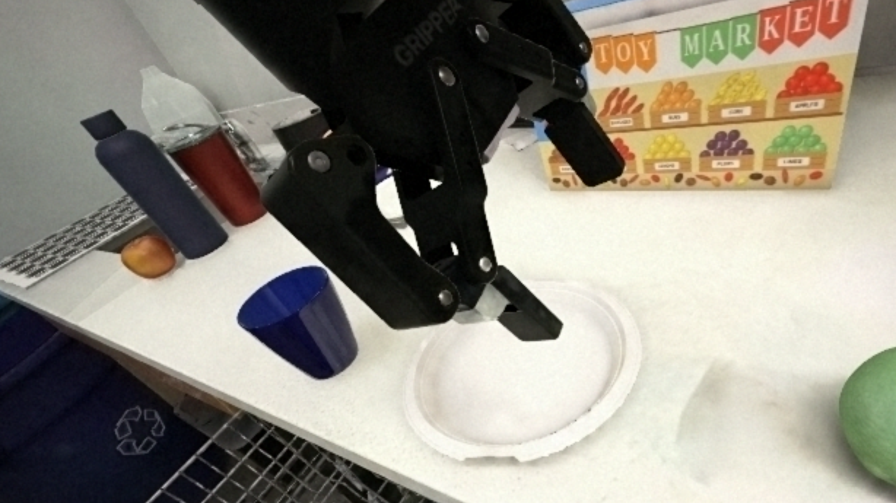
1. Quick one: the navy blue bottle or the blue cup near (299,320), which is farther out from the camera?
Options: the blue cup | the navy blue bottle
the navy blue bottle
2. The apple less wide than 0.03m?
Options: No | Yes
No
3. If you measured from the camera, would the checkered board or the apple be closer?
Options: the apple | the checkered board
the apple
4. Quick question, how long is the blue cup near (299,320)?
Options: 0.202m | 0.100m | 0.409m | 0.049m
0.100m
